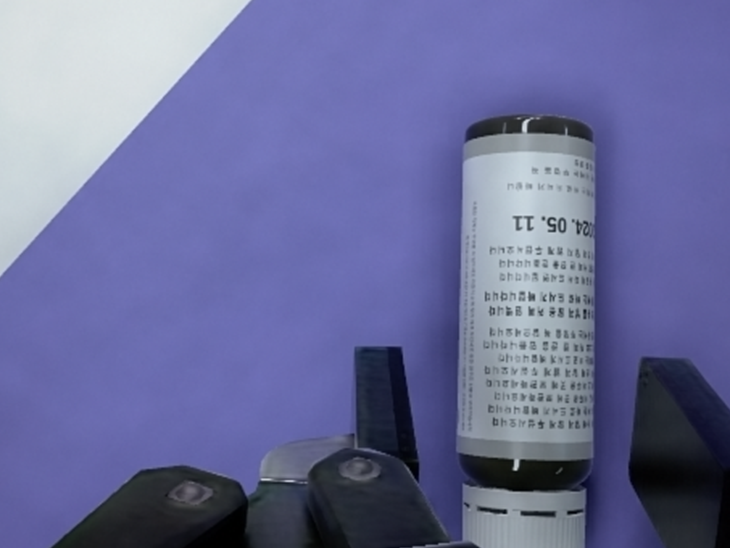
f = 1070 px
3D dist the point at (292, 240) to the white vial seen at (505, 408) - 0.054m
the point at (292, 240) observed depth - 0.205m
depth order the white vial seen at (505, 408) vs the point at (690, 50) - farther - The point at (690, 50)
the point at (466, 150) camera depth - 0.192m
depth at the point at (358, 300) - 0.205m
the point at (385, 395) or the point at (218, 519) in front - The point at (218, 519)
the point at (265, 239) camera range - 0.205m
